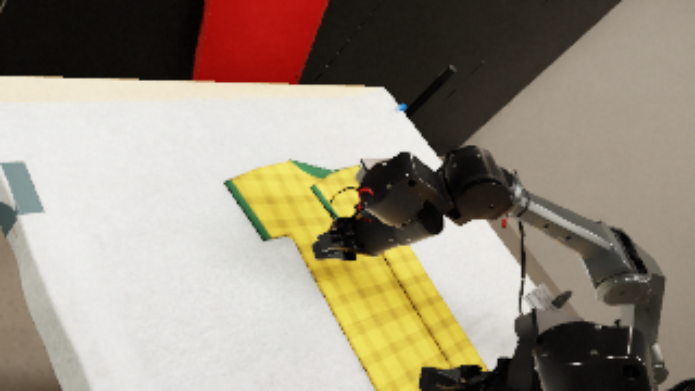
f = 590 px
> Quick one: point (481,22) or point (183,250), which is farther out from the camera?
Checking point (183,250) against point (481,22), the farther from the camera turns out to be point (481,22).
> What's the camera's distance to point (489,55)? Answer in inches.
Point (489,55) lies at roughly 93.5 inches from the camera.
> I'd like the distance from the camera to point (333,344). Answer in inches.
The camera sees point (333,344) at a depth of 29.3 inches.
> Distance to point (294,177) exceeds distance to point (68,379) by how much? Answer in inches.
Along the optical axis, point (294,177) is offset behind point (68,379) by 13.9 inches.
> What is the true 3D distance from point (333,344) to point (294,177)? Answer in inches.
Taking depth into account, point (333,344) and point (294,177) are 10.8 inches apart.
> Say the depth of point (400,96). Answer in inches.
From the lens, point (400,96) is about 87.6 inches away.
